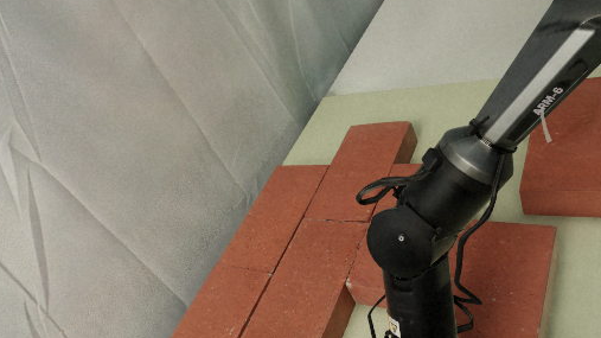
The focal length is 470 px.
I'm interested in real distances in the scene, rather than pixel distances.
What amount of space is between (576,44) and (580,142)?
43.2cm

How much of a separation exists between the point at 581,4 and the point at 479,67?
28.18 inches

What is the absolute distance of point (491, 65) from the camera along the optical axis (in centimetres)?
96.5

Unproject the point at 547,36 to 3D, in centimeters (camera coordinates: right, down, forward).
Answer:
(15.3, -8.2, 31.2)

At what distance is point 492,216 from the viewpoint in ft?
2.288

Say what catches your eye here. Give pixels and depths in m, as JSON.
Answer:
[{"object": "red brick", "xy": [231, 295], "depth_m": 0.714}]

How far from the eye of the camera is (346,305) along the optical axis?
65.4 cm

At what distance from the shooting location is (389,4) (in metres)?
1.374

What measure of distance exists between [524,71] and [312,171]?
559mm

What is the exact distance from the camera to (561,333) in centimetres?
54.2

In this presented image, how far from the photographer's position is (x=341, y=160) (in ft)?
2.796

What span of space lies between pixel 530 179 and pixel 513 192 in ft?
0.204

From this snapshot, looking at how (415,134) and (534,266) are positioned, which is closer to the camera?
(534,266)

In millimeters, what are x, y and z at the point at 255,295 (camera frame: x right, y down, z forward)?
(-67, 189, 694)

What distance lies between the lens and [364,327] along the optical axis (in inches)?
25.31

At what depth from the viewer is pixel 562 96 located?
318 millimetres

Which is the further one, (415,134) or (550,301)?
(415,134)

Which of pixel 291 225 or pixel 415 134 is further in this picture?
pixel 415 134
